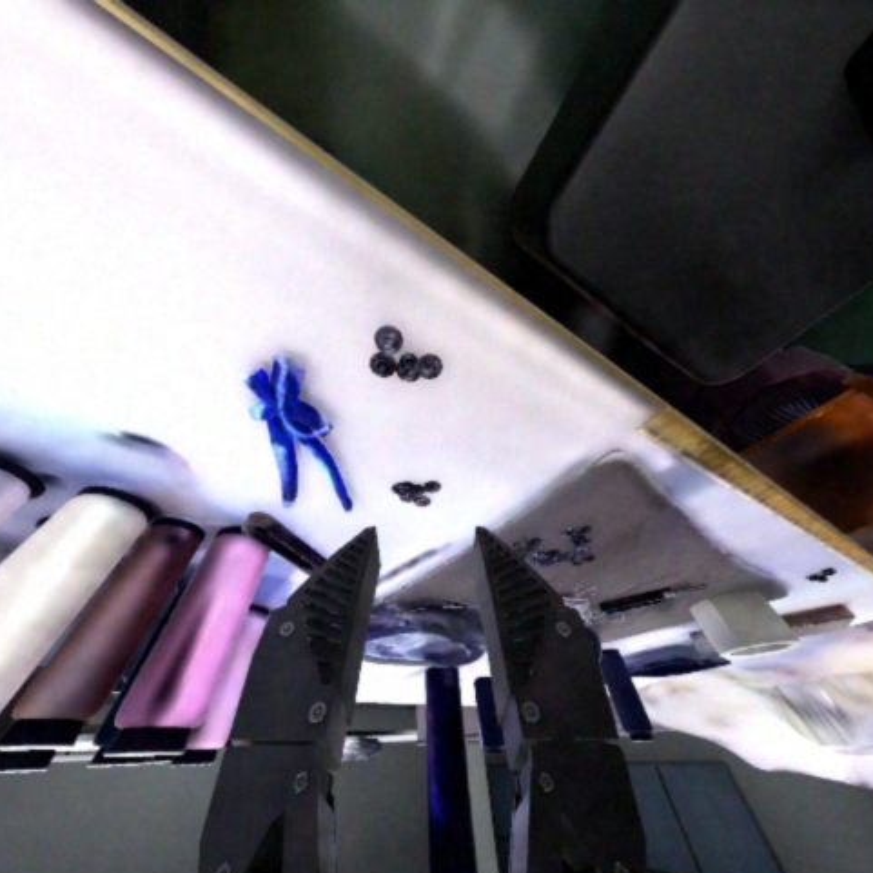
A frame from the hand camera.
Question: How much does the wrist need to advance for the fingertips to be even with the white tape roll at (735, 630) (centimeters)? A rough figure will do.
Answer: 5 centimeters

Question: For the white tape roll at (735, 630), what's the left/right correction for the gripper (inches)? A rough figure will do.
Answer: Right 12 inches

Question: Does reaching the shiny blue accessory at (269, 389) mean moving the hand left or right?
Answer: Left

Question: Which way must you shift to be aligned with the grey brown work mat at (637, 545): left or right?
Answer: Right

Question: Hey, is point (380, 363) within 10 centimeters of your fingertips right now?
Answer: Yes

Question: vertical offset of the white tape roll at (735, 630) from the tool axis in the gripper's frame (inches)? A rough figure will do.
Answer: Down 7 inches

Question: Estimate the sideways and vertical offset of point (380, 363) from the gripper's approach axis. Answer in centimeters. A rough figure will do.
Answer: Left 2 centimeters and up 8 centimeters

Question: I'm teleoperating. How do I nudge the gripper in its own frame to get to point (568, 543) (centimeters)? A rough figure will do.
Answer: Right 11 centimeters, down 5 centimeters and forward 5 centimeters

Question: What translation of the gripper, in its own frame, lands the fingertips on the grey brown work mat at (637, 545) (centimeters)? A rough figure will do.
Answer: Right 16 centimeters, down 6 centimeters and forward 5 centimeters

